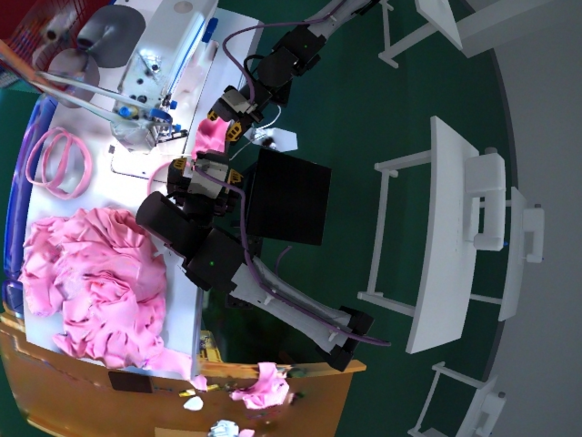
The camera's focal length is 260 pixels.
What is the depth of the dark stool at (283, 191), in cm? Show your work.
Real span ≈ 36.7 cm
Edges: (276, 239), (289, 154)
Apparent span = √((289 − 276)² + (239 − 154)²) = 86 px
Distance = focal length × real span ÷ apparent span = 260 × 36.7 ÷ 86 = 111.0 cm
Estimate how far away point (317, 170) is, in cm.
115.7
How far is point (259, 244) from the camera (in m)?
0.70
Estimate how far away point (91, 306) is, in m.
0.47
